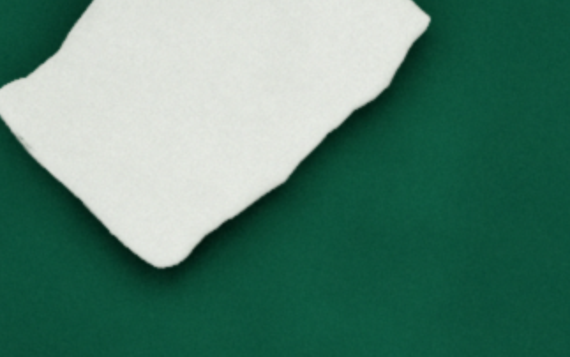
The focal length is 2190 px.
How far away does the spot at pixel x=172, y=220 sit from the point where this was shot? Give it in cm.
36.8cm
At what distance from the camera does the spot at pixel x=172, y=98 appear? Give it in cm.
38.1cm
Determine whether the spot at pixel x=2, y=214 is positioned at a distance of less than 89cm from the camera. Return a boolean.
true
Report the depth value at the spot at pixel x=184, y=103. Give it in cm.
38.0cm
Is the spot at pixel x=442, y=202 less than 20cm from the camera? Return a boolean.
false
